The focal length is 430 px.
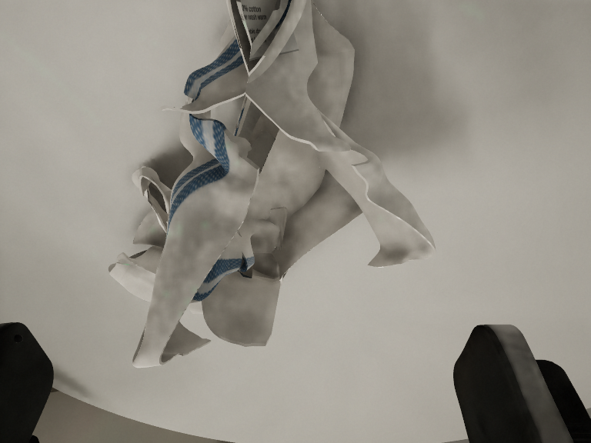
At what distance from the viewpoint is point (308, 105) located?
0.636ft

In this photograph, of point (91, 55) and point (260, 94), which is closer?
point (260, 94)

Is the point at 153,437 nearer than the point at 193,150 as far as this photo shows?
No

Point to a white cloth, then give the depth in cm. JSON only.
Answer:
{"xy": [281, 43], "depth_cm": 16.8}

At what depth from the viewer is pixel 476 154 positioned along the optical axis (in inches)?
12.52

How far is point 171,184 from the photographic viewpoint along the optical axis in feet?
1.126

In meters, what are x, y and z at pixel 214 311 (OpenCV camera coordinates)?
(-0.045, 0.049, 0.238)

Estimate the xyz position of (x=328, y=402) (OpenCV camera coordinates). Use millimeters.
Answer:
(48, 264, 632)

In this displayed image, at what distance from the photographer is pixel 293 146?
274 millimetres

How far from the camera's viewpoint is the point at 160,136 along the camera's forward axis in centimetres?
31.1

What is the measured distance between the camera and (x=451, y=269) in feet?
1.351

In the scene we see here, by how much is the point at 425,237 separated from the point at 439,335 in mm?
302

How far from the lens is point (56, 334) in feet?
1.671

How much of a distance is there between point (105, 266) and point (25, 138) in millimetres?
146

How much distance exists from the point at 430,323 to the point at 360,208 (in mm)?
246

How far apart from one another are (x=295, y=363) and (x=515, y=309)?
0.265m

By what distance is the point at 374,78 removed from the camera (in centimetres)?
27.7

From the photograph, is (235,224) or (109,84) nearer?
(235,224)
